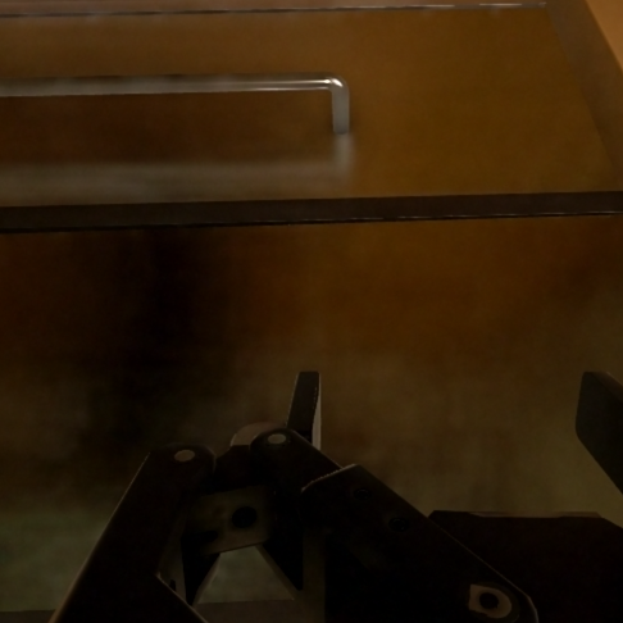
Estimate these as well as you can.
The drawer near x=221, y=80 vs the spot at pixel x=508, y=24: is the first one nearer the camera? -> yes
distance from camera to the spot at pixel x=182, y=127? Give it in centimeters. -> It's about 33.8 centimeters away.
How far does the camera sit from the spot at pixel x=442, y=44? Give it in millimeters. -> 371 millimeters from the camera.
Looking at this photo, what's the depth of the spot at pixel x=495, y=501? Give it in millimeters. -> Estimated at 210 millimeters.
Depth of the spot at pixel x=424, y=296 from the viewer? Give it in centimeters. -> Depth: 26.2 centimeters.
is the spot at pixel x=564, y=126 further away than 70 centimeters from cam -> no
